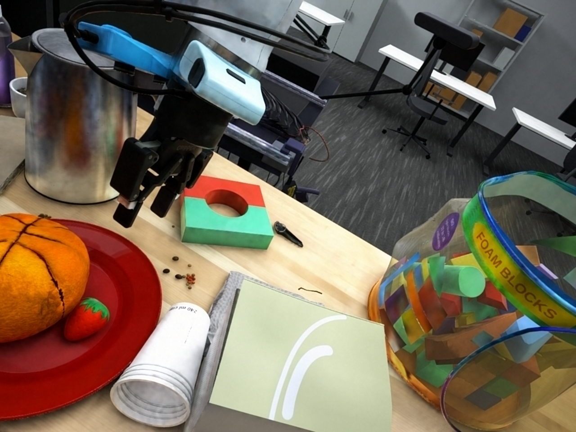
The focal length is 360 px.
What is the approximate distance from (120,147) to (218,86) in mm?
314

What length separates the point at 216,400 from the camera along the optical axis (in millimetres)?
268

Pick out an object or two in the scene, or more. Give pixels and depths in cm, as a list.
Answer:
- small toy fruit (93, 310): 39.6 cm
- large green block (257, 229): 61.3 cm
- white cup (168, 399): 39.1 cm

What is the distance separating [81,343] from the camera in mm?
403

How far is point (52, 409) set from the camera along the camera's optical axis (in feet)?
1.090

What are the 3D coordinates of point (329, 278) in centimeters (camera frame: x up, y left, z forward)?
(-11.4, -7.5, 64.4)

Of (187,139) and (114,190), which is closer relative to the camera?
(187,139)

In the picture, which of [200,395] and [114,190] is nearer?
[200,395]

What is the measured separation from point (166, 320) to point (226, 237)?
206 mm

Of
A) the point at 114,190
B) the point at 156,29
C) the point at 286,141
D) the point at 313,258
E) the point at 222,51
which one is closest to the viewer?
the point at 222,51

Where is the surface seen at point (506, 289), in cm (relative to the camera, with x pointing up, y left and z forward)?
(-7.7, -23.1, 37.5)

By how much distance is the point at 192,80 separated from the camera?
1.037 feet

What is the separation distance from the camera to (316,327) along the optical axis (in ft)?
1.091

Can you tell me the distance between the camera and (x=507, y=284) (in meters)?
0.374

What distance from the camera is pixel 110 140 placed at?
1.704 ft

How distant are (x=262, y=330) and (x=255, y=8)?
286mm

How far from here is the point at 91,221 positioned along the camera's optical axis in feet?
1.776

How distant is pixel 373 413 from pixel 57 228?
377mm
